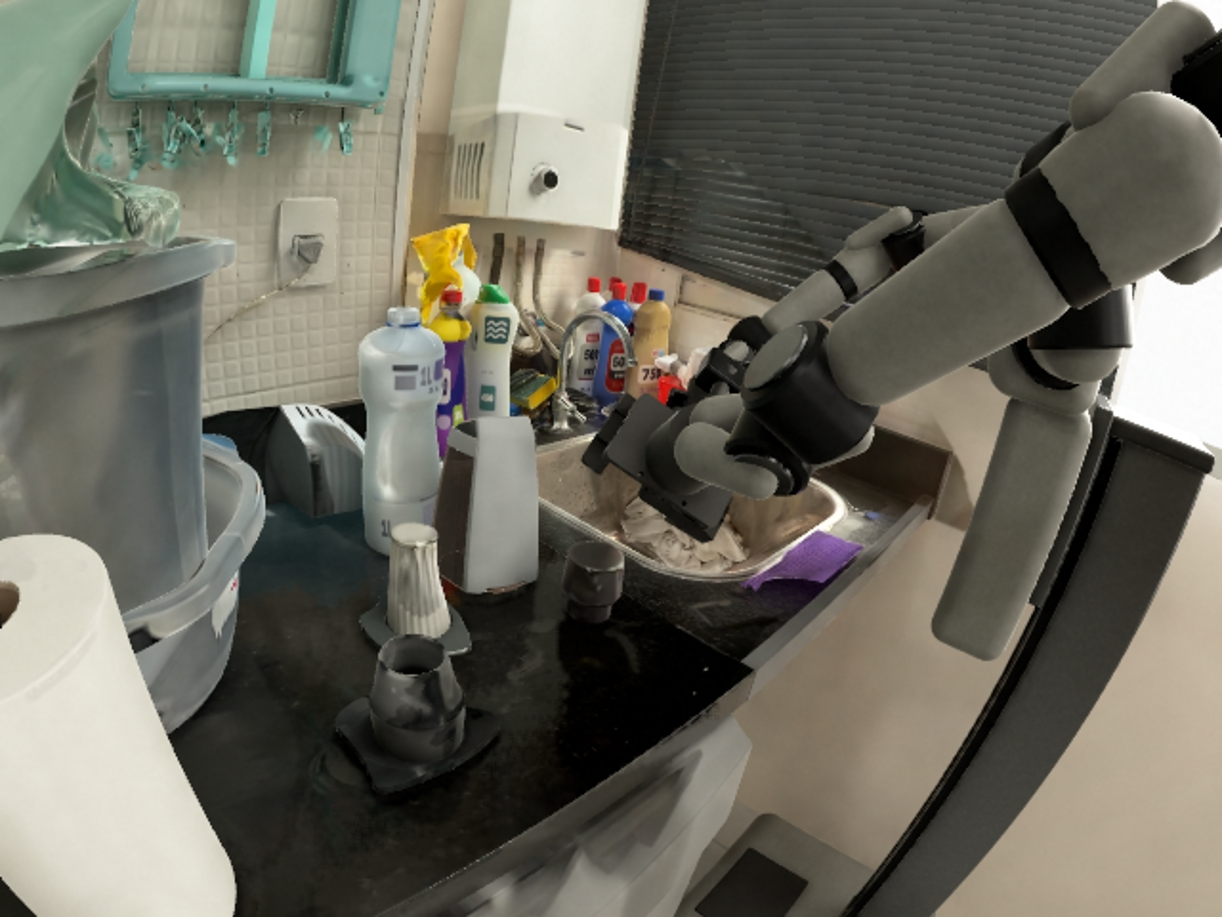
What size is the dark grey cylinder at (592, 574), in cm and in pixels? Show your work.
Actual span ≈ 7.6 cm
Opposite edges: (588, 622), (595, 541)
Span in the image = √((595 - 588)² + (622 - 541)²) = 81 px
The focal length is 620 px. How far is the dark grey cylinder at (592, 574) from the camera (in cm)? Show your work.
Distance = focal length · actual span / span in the image = 620 · 7.6 / 81 = 58.2 cm
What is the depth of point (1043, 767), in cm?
54.6
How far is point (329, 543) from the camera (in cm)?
62.2
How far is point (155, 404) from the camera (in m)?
0.30
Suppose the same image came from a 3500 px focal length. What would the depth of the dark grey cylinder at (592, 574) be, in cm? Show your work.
Distance = focal length · actual span / span in the image = 3500 · 7.6 / 81 = 328.4 cm
